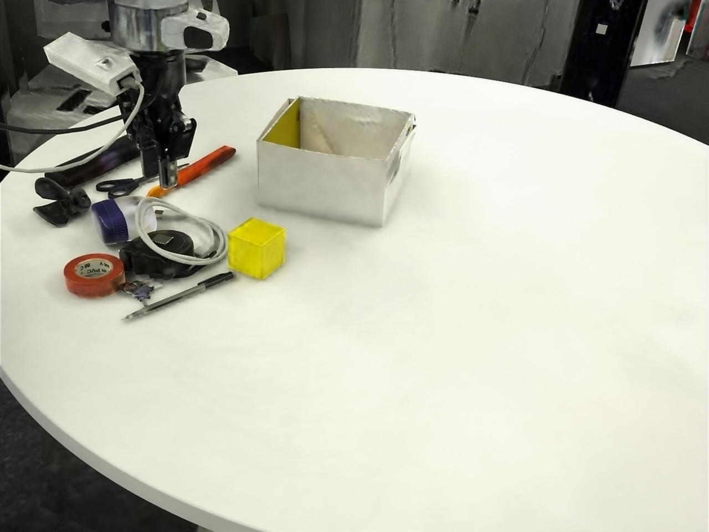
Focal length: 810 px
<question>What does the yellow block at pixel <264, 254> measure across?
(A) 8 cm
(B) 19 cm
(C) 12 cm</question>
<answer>(A) 8 cm</answer>
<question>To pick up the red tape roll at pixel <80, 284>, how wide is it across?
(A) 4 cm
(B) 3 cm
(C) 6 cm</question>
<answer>(C) 6 cm</answer>
